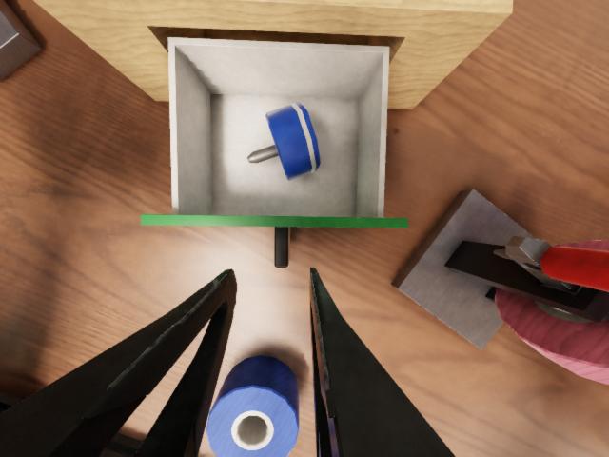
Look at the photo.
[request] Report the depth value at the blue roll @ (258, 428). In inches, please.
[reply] approx. 6.2 in
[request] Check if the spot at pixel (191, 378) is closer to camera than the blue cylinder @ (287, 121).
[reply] yes
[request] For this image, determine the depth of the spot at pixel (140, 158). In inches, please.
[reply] approx. 6.5 in
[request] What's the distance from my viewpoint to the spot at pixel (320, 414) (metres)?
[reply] approx. 0.063 m
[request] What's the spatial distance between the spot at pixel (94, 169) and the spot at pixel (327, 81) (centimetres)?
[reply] approx. 21.4 cm
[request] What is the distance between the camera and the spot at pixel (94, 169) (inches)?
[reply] approx. 6.5 in
